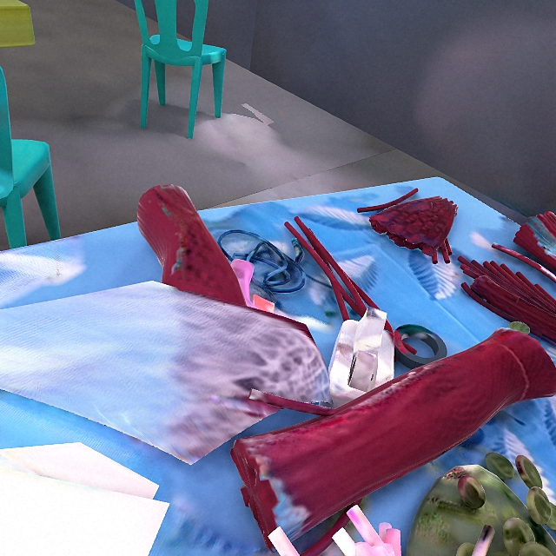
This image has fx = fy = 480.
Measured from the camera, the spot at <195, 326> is 0.401 m away.
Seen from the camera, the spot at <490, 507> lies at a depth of 0.357 m.
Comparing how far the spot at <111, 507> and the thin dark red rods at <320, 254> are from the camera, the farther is the thin dark red rods at <320, 254>.
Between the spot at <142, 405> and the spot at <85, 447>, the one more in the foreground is the spot at <85, 447>.
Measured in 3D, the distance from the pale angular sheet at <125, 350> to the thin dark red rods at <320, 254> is 0.295 m.
